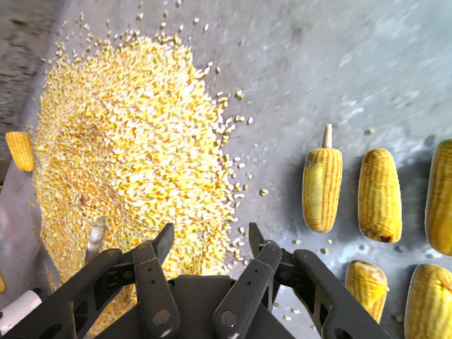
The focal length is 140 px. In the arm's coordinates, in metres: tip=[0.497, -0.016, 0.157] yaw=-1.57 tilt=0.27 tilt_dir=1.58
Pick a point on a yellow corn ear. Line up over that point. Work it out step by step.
Yellow corn ear: at (317, 166)
Where the gripper would land: (239, 185)
Gap right in the image ≈ 0.147 m
Gap up in the image ≈ 0.055 m
Image right, in the arm's axes = (cos(yaw), sin(yaw)) = (cos(-1.57), sin(-1.57)) = (0.001, -1.000)
Image up, in the arm's axes = (-sin(yaw), cos(yaw)) = (1.000, 0.001)
Move = gap right * image right + gap up * image up = 0.147 * (0.001, -1.000) + 0.055 * (1.000, 0.001) = (0.055, -0.147) m
Target = tip + move = (0.497, -0.016) + (0.055, -0.147) = (0.552, -0.163) m
Distance to move = sqrt(0.055^2 + (-0.147)^2) = 0.157 m
Lined up to begin with (within 0.02 m)? 0.157 >= 0.02, so no
